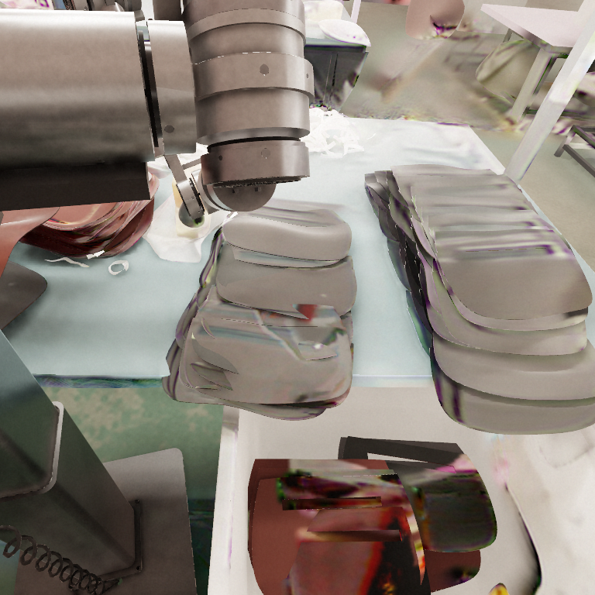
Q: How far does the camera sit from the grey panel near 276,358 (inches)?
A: 28.9 inches
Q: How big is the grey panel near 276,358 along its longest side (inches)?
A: 12.4 inches
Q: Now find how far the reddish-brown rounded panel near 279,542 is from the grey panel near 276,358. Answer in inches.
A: 13.5 inches
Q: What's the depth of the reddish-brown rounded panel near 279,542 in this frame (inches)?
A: 28.6 inches
